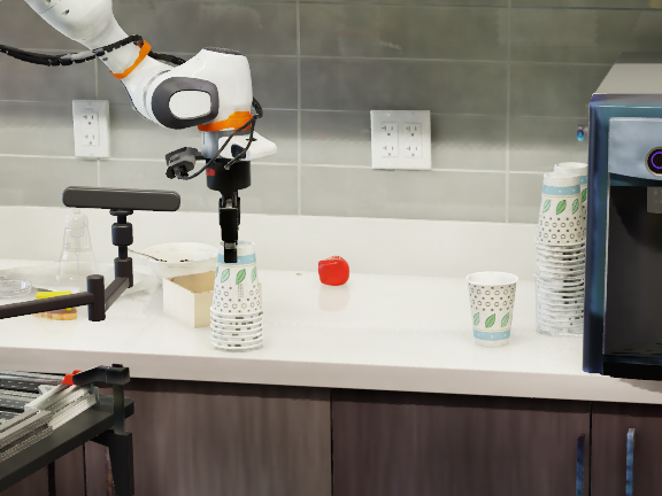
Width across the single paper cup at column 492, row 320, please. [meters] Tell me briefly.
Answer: Somewhere near 0.07 m.
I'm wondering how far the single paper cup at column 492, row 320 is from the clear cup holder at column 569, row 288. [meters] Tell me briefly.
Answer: Somewhere around 0.16 m.
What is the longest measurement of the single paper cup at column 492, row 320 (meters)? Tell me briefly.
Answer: It's 0.13 m long.
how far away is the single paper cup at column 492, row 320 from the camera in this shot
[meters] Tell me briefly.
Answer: Estimated at 3.57 m.
